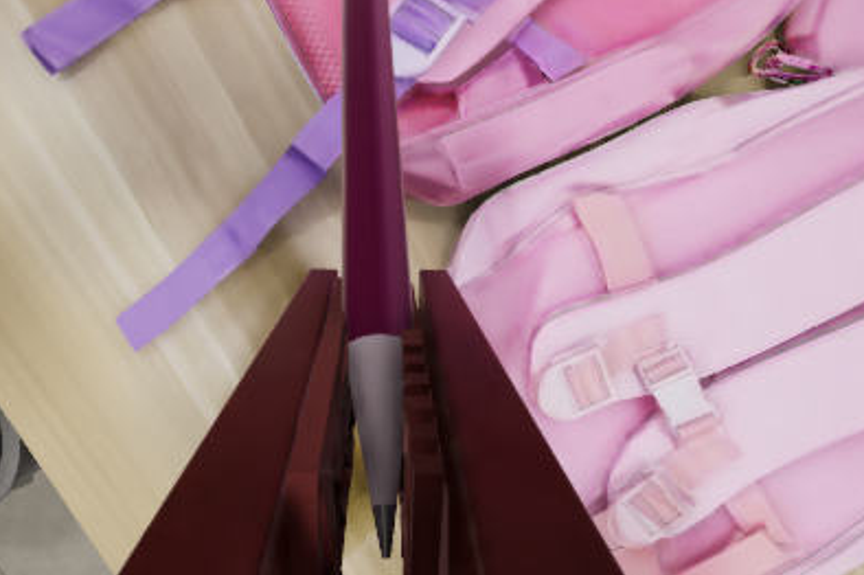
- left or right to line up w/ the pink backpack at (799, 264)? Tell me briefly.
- That's right.
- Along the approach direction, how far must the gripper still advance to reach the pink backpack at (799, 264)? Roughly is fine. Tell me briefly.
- That'd be 20cm.
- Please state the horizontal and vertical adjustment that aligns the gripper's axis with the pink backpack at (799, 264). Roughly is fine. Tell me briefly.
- Move the gripper 22cm right and 5cm down.
